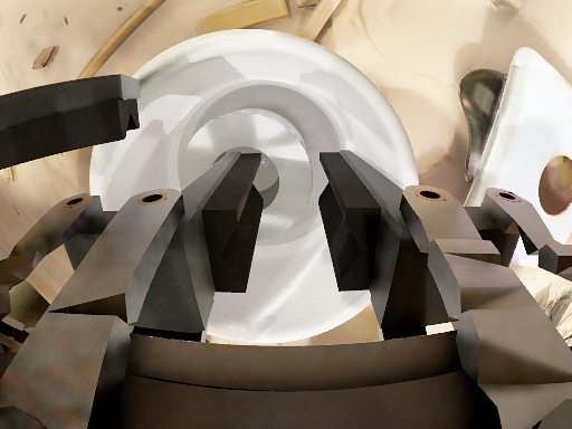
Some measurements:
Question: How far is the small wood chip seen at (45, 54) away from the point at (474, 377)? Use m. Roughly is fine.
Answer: I get 0.21 m.

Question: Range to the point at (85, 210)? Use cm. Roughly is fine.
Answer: 4 cm, roughly.

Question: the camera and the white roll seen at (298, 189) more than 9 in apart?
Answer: No

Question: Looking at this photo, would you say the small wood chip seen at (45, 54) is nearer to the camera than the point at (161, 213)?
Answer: No

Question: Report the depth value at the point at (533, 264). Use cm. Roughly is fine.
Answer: The depth is 15 cm.

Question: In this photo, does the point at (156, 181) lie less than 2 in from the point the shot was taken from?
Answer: No

